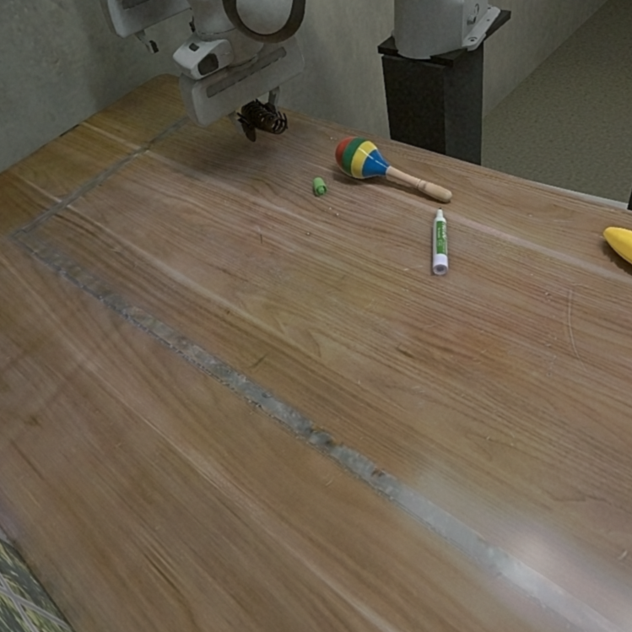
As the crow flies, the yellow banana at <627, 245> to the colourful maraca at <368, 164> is 35.7 cm.
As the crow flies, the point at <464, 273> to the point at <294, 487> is 32.8 cm.
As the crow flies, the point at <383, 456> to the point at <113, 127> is 89.5 cm.
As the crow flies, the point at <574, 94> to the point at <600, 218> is 201.4 cm.
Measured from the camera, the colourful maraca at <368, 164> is 82.1 cm away.
